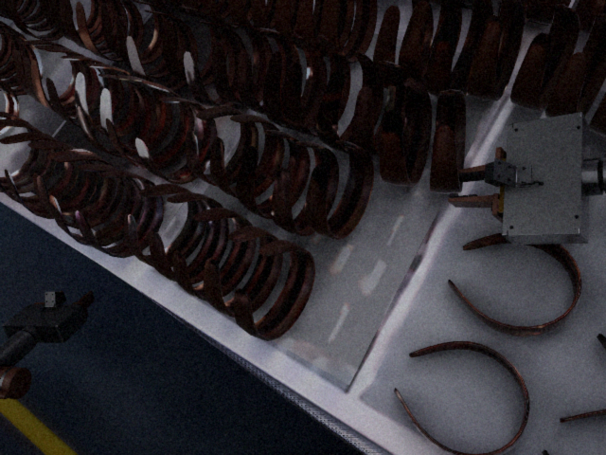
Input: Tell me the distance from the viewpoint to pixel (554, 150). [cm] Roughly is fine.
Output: It's roughly 58 cm from the lens.
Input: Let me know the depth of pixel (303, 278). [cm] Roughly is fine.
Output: Maybe 71 cm.
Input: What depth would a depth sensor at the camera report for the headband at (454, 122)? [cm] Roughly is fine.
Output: The depth is 73 cm.
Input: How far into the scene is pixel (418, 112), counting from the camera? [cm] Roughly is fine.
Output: About 74 cm from the camera.
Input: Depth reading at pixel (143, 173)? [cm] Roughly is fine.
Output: It's roughly 91 cm from the lens.
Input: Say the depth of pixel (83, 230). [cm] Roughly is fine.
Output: About 73 cm.
